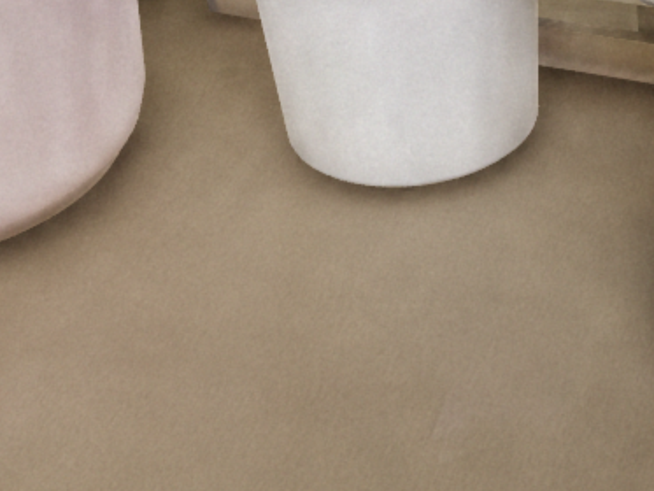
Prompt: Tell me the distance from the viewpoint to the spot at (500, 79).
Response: approximately 537 millimetres

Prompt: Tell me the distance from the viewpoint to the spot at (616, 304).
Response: approximately 497 millimetres

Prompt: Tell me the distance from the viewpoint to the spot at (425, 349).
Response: approximately 492 millimetres

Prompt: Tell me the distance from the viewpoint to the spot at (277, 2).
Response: approximately 529 millimetres

